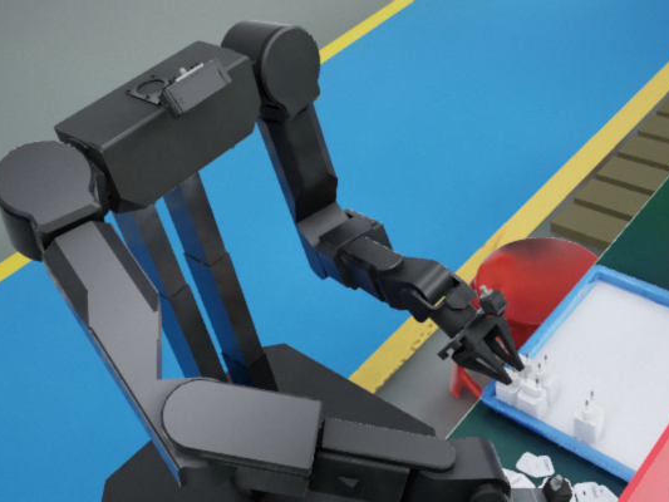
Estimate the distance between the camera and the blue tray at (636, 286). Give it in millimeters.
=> ~1288 millimetres
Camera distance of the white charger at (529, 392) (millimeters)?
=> ~1126 millimetres
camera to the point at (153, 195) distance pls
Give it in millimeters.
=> ~1071 millimetres
